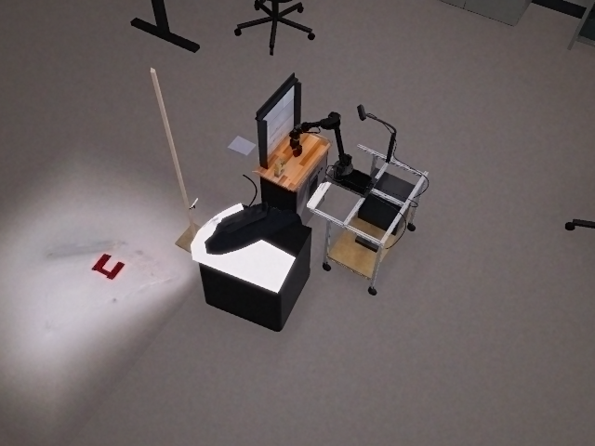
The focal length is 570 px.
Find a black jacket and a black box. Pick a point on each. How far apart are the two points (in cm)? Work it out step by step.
Black jacket: pixel (236, 234), depth ≈ 285.2 cm
Black box: pixel (228, 283), depth ≈ 287.6 cm
Offset across the image ≈ 25.4 cm
Depth offset = 287.6 - 285.2 = 2.4 cm
Distance = √(offset across the image² + depth offset²) = √(25.4² + 2.4²) = 25.5 cm
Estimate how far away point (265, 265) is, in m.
2.79
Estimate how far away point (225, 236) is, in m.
2.85
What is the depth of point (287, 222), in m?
2.92
